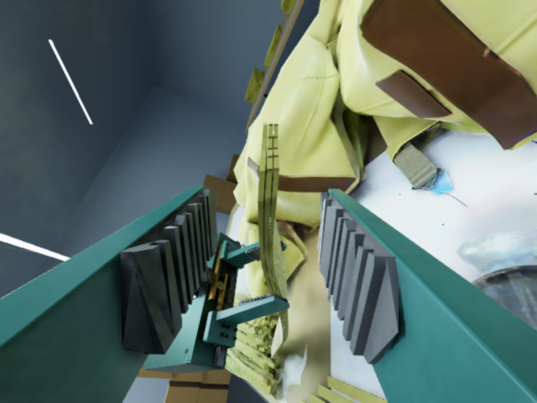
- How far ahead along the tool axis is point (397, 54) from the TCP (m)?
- Along the gripper's pointing direction, point (397, 54) lies ahead of the fingertips by 0.10 metres.
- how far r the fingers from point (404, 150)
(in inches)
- The Euclidean distance from the gripper fingertips to point (404, 150) is 13 inches.
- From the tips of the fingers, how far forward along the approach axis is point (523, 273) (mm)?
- Along where the gripper points, the separation between its tips and point (523, 273) is 54 millimetres.
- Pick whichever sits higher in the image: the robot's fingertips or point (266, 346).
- The robot's fingertips are higher in the image.
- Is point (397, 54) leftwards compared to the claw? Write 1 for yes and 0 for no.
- 0
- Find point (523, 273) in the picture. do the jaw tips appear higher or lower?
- In the picture, the jaw tips appear higher than point (523, 273).
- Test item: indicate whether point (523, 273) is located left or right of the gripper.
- Relative to the gripper, point (523, 273) is on the right.
